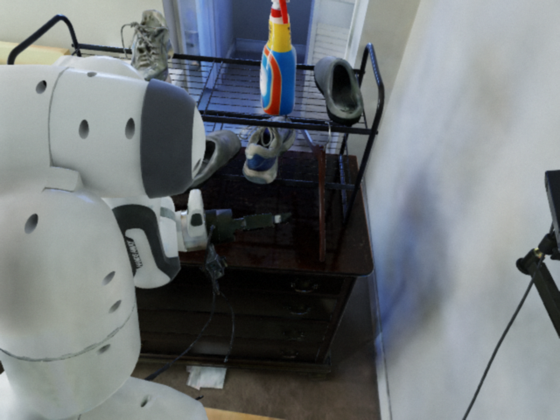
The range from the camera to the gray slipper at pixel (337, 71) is 0.98 metres.
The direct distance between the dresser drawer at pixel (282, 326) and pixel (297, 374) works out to 0.44 metres.
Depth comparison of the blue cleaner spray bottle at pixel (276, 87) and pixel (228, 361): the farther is pixel (228, 361).
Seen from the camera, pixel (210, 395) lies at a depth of 1.47 metres.
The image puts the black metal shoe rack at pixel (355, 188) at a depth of 0.97 metres.
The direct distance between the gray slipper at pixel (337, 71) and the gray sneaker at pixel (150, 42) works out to 0.47 metres.
